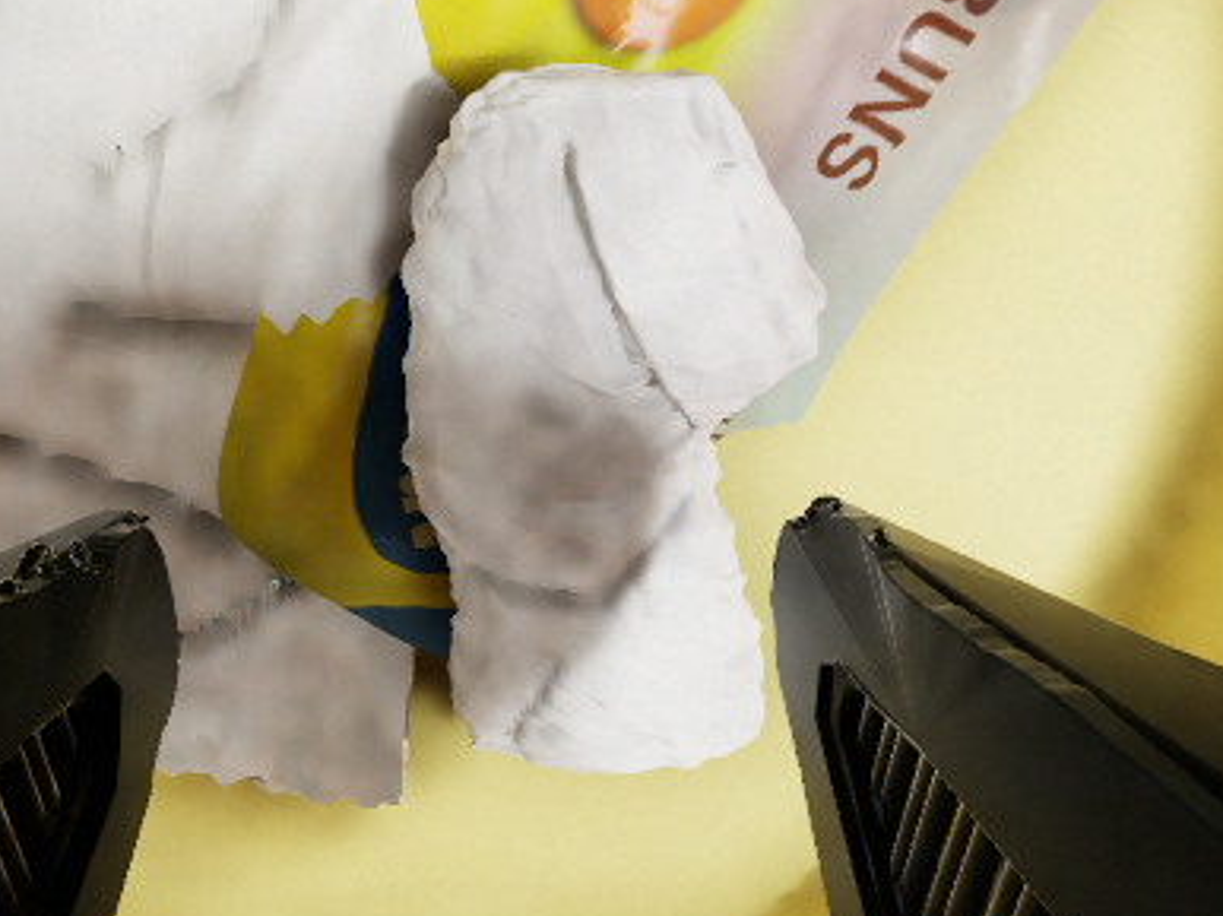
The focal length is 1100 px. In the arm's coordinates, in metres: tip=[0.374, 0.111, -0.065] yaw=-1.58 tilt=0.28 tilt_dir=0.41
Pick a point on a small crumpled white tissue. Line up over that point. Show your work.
Small crumpled white tissue: at (540, 340)
Spot straight below the gripper: (520, 504)
Gap right in the picture: about 0.002 m
Gap up in the picture: about 0.015 m
Picture right, in the arm's axes = (cos(yaw), sin(yaw)) = (cos(-1.58), sin(-1.58)) = (-0.009, -1.000)
Picture up, in the arm's axes = (-sin(yaw), cos(yaw)) = (1.000, -0.009)
Move = gap right * picture right + gap up * picture up = 0.002 * (-0.009, -1.000) + 0.015 * (1.000, -0.009) = (0.015, -0.002) m
New position = tip + move = (0.374, 0.111) + (0.015, -0.002) = (0.389, 0.109) m
Length of the move = sqrt(0.015^2 + (-0.002)^2) = 0.015 m
Lined up before the move (within 0.02 m)? 0.015 < 0.02, so yes
